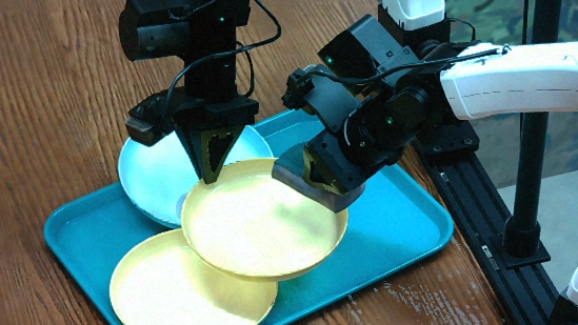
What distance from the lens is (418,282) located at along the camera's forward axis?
6.192 feet

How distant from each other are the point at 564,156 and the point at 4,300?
147.4 cm

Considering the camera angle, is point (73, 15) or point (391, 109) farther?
point (73, 15)

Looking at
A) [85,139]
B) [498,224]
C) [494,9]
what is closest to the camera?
[498,224]

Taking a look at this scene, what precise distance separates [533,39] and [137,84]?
2.076 feet

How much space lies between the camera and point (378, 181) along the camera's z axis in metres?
2.010

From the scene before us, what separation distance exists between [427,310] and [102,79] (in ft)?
1.868

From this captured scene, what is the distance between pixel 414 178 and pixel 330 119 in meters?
0.316

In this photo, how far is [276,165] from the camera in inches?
72.14

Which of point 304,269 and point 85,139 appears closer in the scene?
point 304,269

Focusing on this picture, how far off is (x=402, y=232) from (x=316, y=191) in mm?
178

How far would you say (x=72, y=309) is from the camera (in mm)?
1861

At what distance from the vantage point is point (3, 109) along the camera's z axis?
2123mm

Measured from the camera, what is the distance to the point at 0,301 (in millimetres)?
1872

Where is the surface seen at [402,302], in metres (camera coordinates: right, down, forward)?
(0.126, 0.155, 1.864)

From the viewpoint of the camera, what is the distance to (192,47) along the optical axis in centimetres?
184.0

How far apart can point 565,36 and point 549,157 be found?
10.82 inches

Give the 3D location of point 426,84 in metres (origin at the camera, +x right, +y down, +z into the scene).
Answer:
(0.129, -0.073, 1.576)

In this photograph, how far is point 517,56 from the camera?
151.8 cm

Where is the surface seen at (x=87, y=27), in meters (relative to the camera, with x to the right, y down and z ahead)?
(-0.268, -0.179, 2.251)

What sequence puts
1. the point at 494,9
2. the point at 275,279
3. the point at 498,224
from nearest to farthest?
1. the point at 275,279
2. the point at 498,224
3. the point at 494,9

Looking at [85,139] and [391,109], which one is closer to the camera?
[391,109]

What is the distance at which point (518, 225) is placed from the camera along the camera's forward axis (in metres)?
1.863
